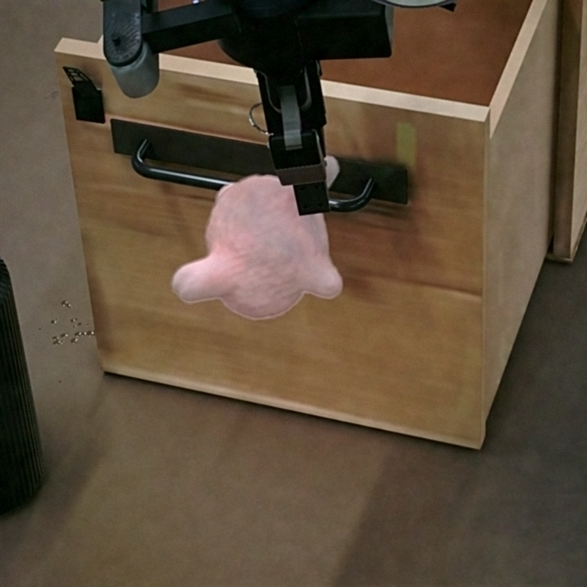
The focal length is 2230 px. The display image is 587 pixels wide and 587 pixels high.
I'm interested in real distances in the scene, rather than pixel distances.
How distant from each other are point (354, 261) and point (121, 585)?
0.925ft

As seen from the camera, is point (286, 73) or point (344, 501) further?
point (344, 501)

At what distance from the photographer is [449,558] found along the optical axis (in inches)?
62.05

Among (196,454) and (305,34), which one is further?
(196,454)

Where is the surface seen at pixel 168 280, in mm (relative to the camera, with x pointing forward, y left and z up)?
(1621, 91, 9)

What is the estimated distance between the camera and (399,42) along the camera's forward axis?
1.81 m

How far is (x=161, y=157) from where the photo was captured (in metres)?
1.53

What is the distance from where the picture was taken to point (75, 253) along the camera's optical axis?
1822mm

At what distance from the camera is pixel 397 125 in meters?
1.45

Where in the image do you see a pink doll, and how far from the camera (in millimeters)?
(266, 272), 1358 millimeters

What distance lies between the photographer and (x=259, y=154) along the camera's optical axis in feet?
4.91

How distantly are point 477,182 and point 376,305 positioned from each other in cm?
15.0

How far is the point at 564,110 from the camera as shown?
168.1 centimetres

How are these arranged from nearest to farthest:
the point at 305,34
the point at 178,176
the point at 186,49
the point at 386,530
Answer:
the point at 305,34 < the point at 178,176 < the point at 386,530 < the point at 186,49

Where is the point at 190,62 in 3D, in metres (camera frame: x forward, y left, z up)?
(1.480, 0.068, 0.153)

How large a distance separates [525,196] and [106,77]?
0.34 metres

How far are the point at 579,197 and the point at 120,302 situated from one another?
0.38 meters

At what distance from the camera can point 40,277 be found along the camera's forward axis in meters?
1.80
